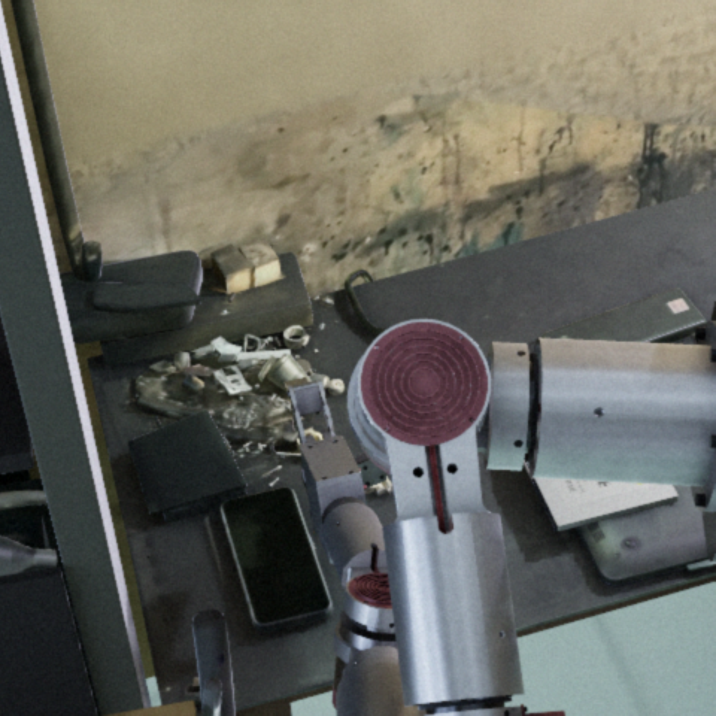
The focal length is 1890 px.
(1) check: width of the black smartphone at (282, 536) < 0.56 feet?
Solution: Yes.
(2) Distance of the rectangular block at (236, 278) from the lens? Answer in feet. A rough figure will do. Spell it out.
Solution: Seven feet.
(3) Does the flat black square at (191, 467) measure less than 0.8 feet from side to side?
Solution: Yes.
